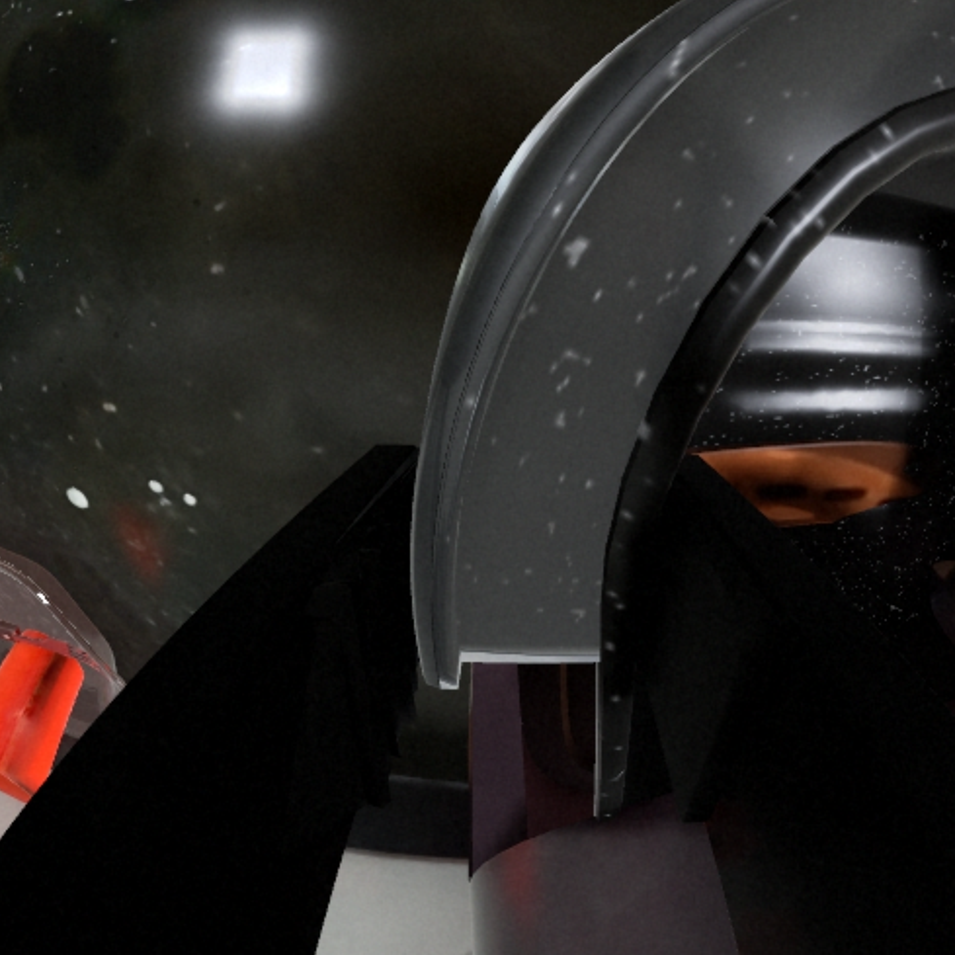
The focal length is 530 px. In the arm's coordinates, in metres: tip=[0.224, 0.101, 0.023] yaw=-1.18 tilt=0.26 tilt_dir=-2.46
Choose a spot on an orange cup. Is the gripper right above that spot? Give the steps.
Orange cup: pixel (12, 747)
Spot straight below the gripper: (511, 324)
Offset right in the picture: about -0.326 m
Offset up in the picture: about -0.190 m
Picture right, in the arm's axes = (cos(yaw), sin(yaw)) = (cos(-1.18), sin(-1.18)) = (0.381, -0.925)
Picture up, in the arm's axes = (-sin(yaw), cos(yaw)) = (0.925, 0.381)
Move = offset right * picture right + offset up * picture up = -0.326 * (0.381, -0.925) + (-0.190) * (0.925, 0.381) = (-0.300, 0.229) m
Goal = tip + move = (0.224, 0.101) + (-0.300, 0.229) = (-0.076, 0.330) m
Length of the move = sqrt((-0.300)^2 + 0.229^2) = 0.377 m
Lined up (within 0.02 m)? 0.377 >= 0.02, so no
